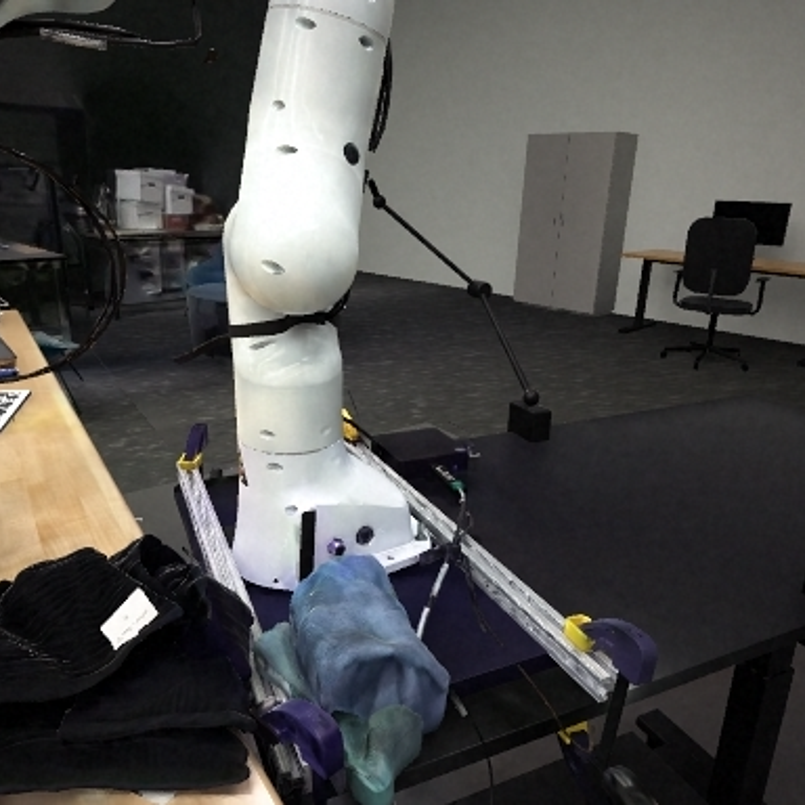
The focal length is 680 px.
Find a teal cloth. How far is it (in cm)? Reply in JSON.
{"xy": [380, 715], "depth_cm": 50.8}
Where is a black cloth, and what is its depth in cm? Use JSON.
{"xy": [74, 650], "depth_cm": 48.9}
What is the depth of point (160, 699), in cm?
46.4
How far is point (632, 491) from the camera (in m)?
0.987
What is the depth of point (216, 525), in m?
0.785
